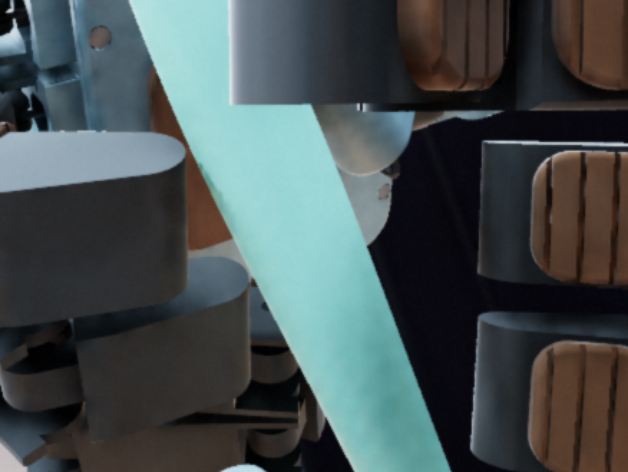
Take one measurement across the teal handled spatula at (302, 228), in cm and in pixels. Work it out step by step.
Actual size ≈ 1.5 cm
Edges: (243, 257), (351, 206)
Apparent size = √((351 - 243)² + (257 - 206)²) = 119 px
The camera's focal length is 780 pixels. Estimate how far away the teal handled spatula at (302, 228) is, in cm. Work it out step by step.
Depth = focal length · actual size / apparent size = 780 · 1.5 / 119 = 9.8 cm
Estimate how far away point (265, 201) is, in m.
0.09
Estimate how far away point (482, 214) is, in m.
0.11
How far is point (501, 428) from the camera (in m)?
0.11
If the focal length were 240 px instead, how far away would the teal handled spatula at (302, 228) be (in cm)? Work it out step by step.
Depth = focal length · actual size / apparent size = 240 · 1.5 / 119 = 3.0 cm
